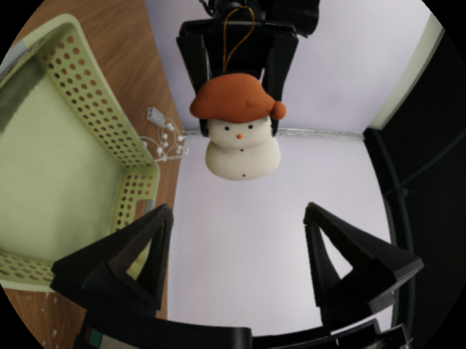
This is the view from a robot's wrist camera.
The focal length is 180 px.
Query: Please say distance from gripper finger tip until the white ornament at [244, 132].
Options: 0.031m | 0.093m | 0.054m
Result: 0.054m
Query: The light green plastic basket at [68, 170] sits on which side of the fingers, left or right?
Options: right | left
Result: left
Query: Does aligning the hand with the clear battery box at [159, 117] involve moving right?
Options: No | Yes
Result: No
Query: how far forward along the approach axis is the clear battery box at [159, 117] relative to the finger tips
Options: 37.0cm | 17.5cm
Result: 37.0cm
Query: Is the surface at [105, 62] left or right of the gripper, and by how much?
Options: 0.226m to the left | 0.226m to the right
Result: 0.226m to the left
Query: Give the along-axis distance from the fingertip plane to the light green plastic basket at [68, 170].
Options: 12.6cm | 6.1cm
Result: 6.1cm
